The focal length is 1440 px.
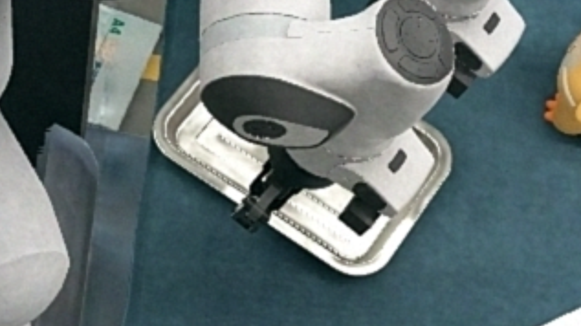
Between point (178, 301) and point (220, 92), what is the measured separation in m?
0.329

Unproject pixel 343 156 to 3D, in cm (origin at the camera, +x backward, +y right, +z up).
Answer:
(-111.6, 4.1, 0.5)

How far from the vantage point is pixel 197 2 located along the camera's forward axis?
4.768ft

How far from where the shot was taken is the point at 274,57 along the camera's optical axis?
1.011 m

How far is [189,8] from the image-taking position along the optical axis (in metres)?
1.449

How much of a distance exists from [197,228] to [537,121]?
37.4 cm

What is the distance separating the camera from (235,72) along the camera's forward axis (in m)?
1.012

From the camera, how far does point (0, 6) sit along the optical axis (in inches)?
29.89

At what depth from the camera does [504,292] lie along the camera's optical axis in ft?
4.462

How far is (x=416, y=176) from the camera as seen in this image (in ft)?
3.806

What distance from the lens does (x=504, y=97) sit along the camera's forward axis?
57.71 inches

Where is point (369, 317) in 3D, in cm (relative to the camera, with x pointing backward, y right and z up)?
(-132.2, 7.3, -14.3)

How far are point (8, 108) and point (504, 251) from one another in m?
0.659

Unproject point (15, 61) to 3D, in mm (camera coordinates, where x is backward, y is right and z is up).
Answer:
(-1633, -308, 114)

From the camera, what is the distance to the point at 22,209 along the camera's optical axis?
0.887 m
